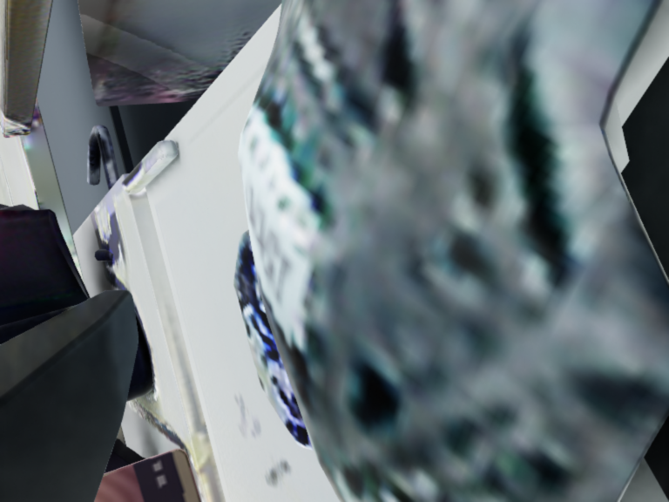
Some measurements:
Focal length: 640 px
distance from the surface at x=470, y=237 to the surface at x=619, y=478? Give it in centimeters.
3.5
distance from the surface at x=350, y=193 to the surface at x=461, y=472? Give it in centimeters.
4.1
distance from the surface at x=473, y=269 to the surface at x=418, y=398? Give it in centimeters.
2.1
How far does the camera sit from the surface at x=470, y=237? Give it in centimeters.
7.5
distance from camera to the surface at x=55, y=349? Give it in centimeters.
7.9
